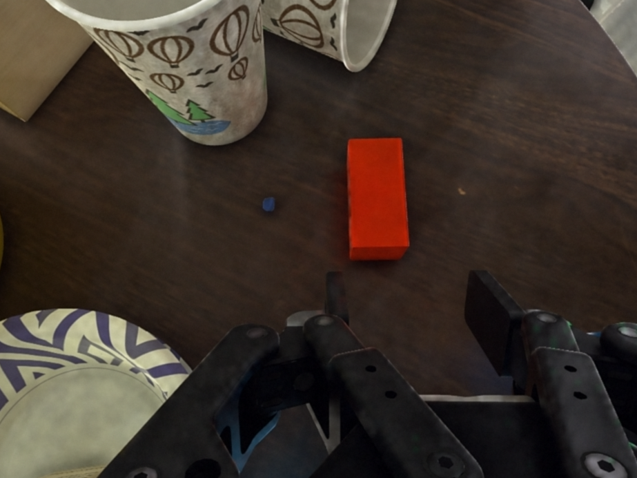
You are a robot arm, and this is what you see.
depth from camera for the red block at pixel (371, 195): approx. 223 mm
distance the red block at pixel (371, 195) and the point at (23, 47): approx. 212 mm
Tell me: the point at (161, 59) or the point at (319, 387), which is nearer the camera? the point at (319, 387)
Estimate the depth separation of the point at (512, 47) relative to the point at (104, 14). approx. 71 mm
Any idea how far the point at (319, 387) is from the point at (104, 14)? approx. 197 mm
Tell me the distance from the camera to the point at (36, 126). approx. 272 mm
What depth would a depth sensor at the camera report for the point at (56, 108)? approx. 275 mm
